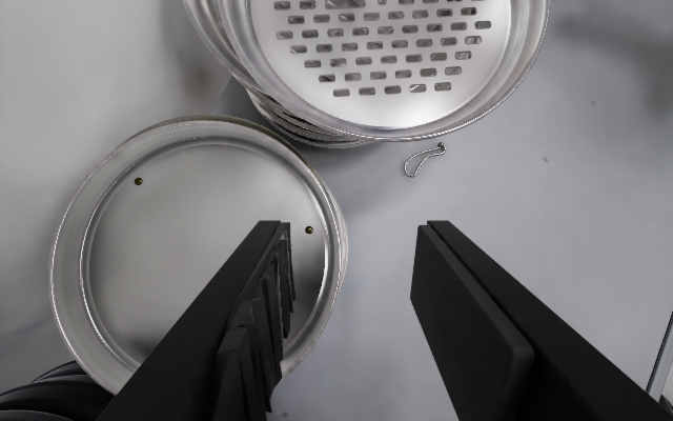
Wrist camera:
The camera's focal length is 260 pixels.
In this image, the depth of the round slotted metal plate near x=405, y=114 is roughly 124 millimetres.
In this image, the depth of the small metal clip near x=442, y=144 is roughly 218 millimetres.
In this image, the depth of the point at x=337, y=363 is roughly 206 millimetres.
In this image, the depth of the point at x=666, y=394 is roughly 575 millimetres.
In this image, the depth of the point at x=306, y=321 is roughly 141 millimetres.
